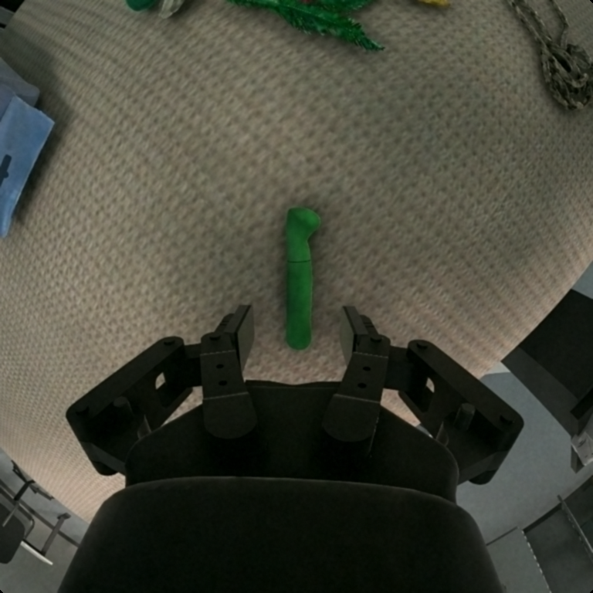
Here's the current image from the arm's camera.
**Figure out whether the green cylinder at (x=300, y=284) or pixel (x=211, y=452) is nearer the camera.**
pixel (x=211, y=452)

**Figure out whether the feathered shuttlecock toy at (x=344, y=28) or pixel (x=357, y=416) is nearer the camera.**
pixel (x=357, y=416)

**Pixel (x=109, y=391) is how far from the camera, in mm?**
roughly 74 mm

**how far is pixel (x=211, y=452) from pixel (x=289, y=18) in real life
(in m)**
roughly 0.192 m

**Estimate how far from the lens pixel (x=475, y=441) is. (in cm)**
roughly 6.4 cm

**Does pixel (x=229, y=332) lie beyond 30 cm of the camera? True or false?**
false

